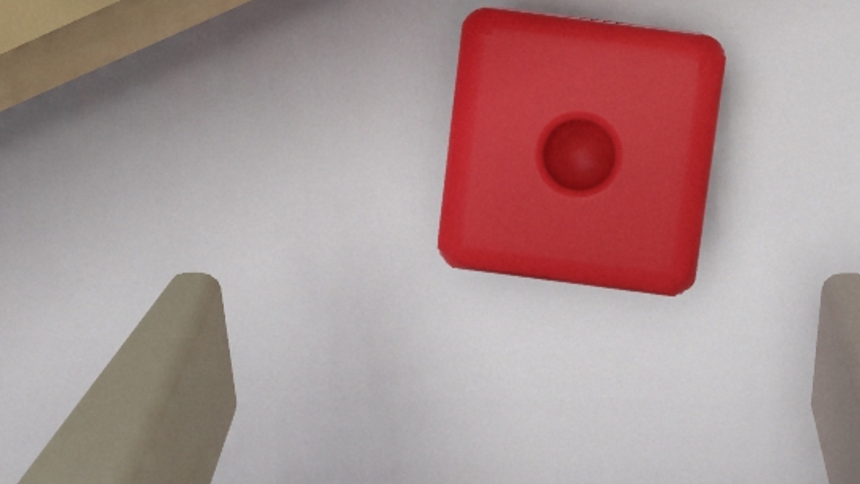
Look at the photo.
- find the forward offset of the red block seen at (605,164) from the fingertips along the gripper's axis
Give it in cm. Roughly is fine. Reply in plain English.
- Projected onto the approach axis, the distance from the fingertips to the red block seen at (605,164) comes to 3 centimeters.
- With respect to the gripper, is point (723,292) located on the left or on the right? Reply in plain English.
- From the hand's current position, point (723,292) is to the right.
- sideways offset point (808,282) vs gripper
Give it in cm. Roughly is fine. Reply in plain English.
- The arm's lateral step to align the jaws with point (808,282) is 4 centimeters right.
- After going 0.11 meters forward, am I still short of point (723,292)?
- No.
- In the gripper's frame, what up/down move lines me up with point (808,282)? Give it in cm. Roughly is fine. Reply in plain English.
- The up/down move of the end effector in its own frame that lines it up with point (808,282) is 2 centimeters down.
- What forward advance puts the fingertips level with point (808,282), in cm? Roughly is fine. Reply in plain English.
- In the gripper's forward direction, the gap from the tips to point (808,282) measures 5 centimeters.
